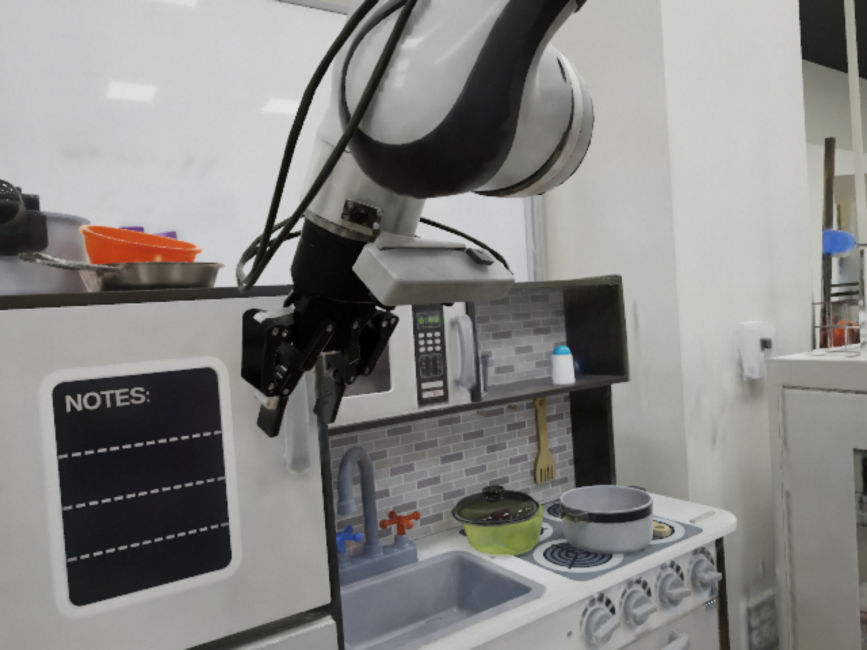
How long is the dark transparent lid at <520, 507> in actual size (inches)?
Probably 5 in.
